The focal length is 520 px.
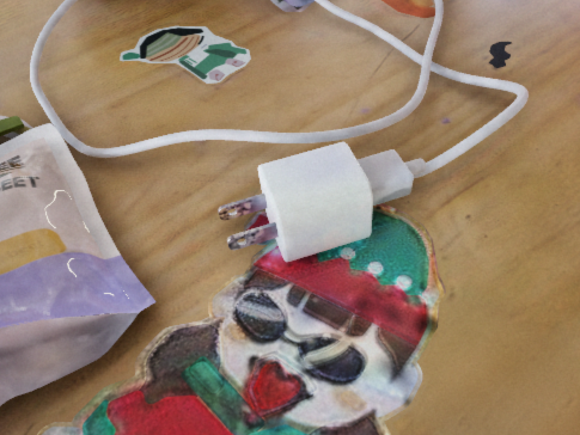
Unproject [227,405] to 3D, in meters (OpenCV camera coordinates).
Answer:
(-0.017, 0.051, 0.141)

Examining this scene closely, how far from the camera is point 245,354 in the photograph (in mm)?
150

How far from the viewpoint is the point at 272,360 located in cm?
14.8

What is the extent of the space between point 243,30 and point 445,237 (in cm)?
15.5

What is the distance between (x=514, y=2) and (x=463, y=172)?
0.122 metres

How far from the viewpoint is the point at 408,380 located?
0.463 feet

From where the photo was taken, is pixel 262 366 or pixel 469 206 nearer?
pixel 262 366

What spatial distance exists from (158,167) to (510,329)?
13.6cm

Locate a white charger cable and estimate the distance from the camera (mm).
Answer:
[48, 28], 235 mm

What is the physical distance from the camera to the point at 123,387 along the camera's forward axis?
147 millimetres

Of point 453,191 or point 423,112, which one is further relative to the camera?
point 423,112

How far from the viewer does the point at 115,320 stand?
148mm

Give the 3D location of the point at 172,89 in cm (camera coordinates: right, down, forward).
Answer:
(-5.3, -5.8, 23.7)

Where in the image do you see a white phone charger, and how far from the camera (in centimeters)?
[340,206], 15.3 centimeters

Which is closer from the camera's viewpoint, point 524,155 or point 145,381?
point 145,381

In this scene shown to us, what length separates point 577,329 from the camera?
5.76 inches

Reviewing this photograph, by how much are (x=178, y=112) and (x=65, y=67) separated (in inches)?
2.96

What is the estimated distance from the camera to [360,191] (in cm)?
15.3

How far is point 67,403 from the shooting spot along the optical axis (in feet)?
0.479
